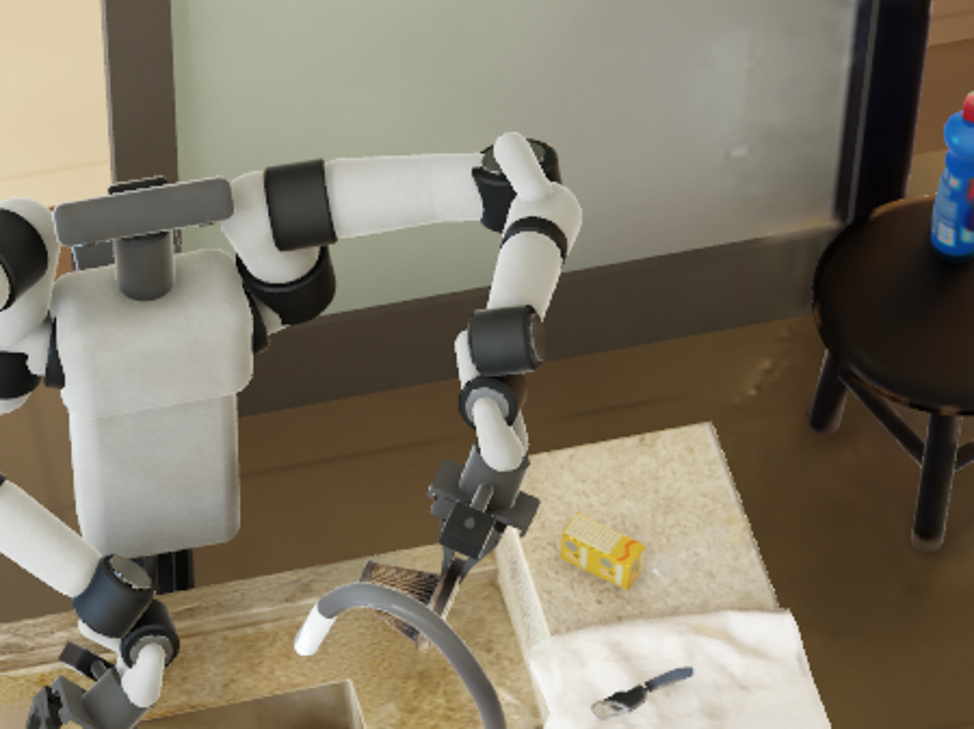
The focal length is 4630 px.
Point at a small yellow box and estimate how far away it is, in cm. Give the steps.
Location: (578, 541)
Edges: (562, 531), (641, 570)
Span in pixels = √((641 − 562)² + (570 − 531)²) = 88 px
Physical span ≈ 8.7 cm
Distance from the camera = focal length × physical span ÷ span in pixels = 4630 × 8.7 ÷ 88 = 457.7 cm
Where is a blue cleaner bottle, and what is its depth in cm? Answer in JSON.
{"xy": [962, 236], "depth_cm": 595.8}
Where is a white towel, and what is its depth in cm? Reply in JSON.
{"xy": [739, 710], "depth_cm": 449.8}
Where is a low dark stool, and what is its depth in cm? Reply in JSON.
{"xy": [903, 316], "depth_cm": 594.7}
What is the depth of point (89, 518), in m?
4.90
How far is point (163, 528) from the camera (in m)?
4.93
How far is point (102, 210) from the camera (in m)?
4.57
